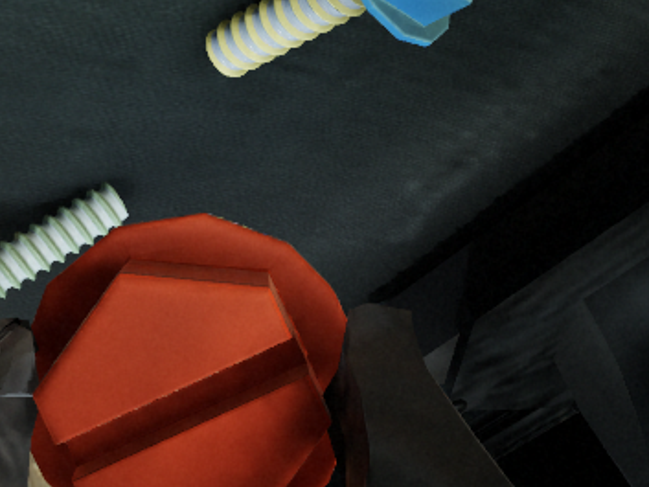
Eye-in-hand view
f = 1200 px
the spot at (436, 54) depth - 29.5 cm.
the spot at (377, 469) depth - 9.5 cm.
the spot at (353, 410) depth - 10.4 cm.
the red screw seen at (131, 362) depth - 10.8 cm.
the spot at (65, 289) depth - 11.8 cm.
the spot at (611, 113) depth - 36.1 cm.
